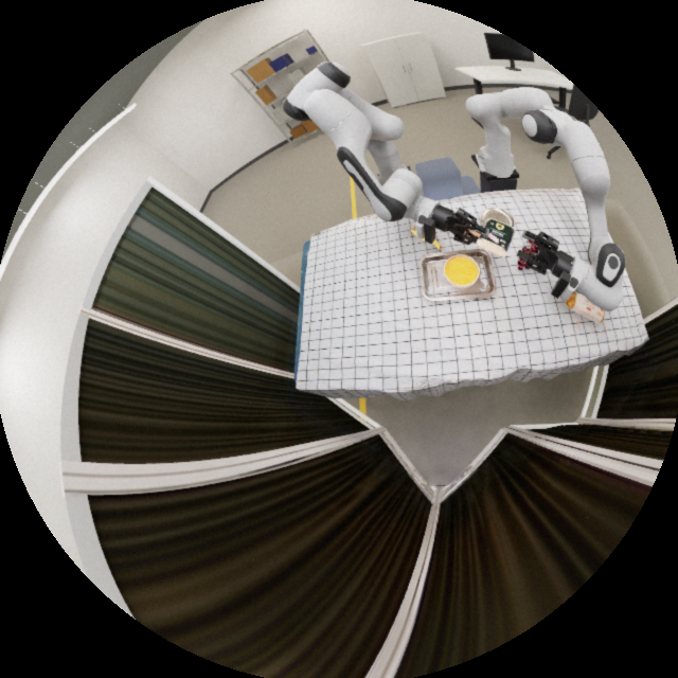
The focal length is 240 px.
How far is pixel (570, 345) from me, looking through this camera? 19.1in
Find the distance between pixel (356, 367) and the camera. 31.2in
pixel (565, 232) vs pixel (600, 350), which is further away pixel (565, 232)
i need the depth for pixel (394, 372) 28.6in
